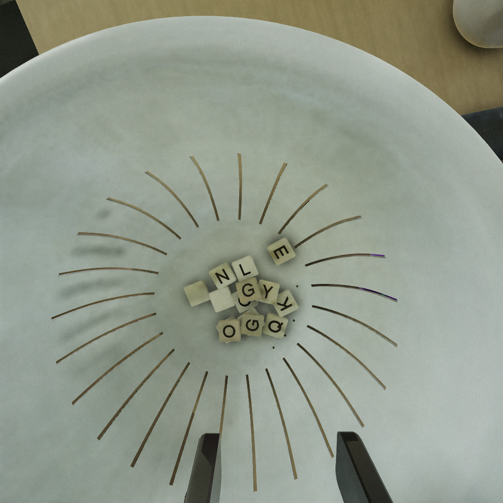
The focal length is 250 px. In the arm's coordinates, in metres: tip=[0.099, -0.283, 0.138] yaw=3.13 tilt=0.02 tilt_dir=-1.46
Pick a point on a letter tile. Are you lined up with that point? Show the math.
Letter tile: pixel (230, 328)
Spot straight below the gripper: (263, 325)
Offset right in the image ≈ -0.029 m
Offset up in the image ≈ -0.001 m
Image right, in the arm's axes = (cos(yaw), sin(yaw)) = (cos(3.13), sin(3.13)) = (-1.000, 0.012)
Image up, in the arm's axes = (-sin(yaw), cos(yaw)) = (-0.012, -1.000)
Move = offset right × image right + offset up × image up = -0.029 × (-1.000, 0.012) + (-0.001) × (-0.012, -1.000) = (0.029, 0.001) m
Target = tip + move = (0.099, -0.283) + (0.029, 0.001) = (0.128, -0.282) m
Length of the move = √(0.029² + 0.001²) = 0.029 m
Lined up (within 0.02 m)? 0.029 ≥ 0.02, so no
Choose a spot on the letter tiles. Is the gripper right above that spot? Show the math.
Letter tiles: pixel (285, 251)
Spot straight below the gripper: (263, 325)
Offset right in the image ≈ 0.018 m
Offset up in the image ≈ 0.066 m
Image right, in the arm's axes = (cos(yaw), sin(yaw)) = (cos(3.13), sin(3.13)) = (-1.000, 0.012)
Image up, in the arm's axes = (-sin(yaw), cos(yaw)) = (-0.012, -1.000)
Move = offset right × image right + offset up × image up = 0.018 × (-1.000, 0.012) + 0.066 × (-0.012, -1.000) = (-0.019, -0.066) m
Target = tip + move = (0.099, -0.283) + (-0.019, -0.066) = (0.080, -0.349) m
Length of the move = √((-0.019)² + (-0.066)²) = 0.069 m
Lined up (within 0.02 m)? 0.069 ≥ 0.02, so no
